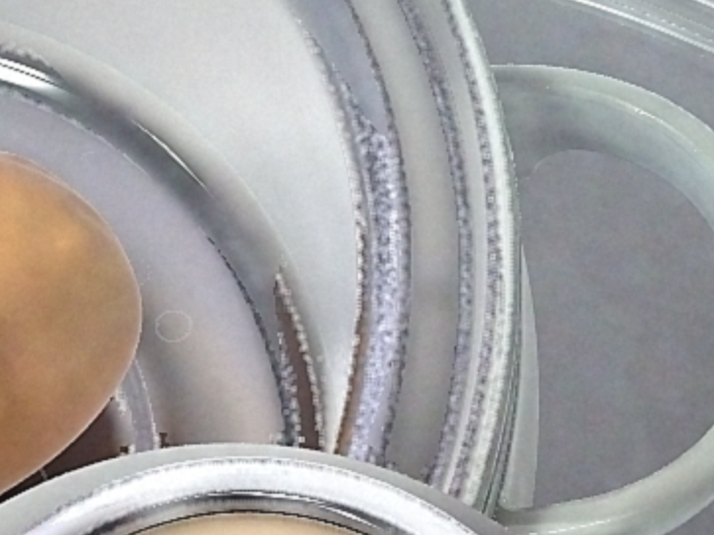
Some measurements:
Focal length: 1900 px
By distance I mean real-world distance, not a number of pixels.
<question>Can you measure the spot at pixel 59,486 to the spot at pixel 178,524? A rough figure will do.</question>
<answer>3 centimetres</answer>
<question>Can you measure the spot at pixel 419,486 to the spot at pixel 189,457? A rough figure will do.</question>
<answer>2 centimetres</answer>
<question>Can you measure the spot at pixel 321,476 to the spot at pixel 374,469? A rough figure will do.</question>
<answer>3 centimetres</answer>
<question>What's the depth to the spot at pixel 419,486? A rough figure will do.</question>
<answer>15 centimetres</answer>
<question>Which is nearer in depth, the spot at pixel 154,510 or the spot at pixel 374,469?</question>
<answer>the spot at pixel 154,510</answer>
<question>I'd like the distance from the camera to the spot at pixel 321,476. A rough figure will do.</question>
<answer>12 centimetres</answer>
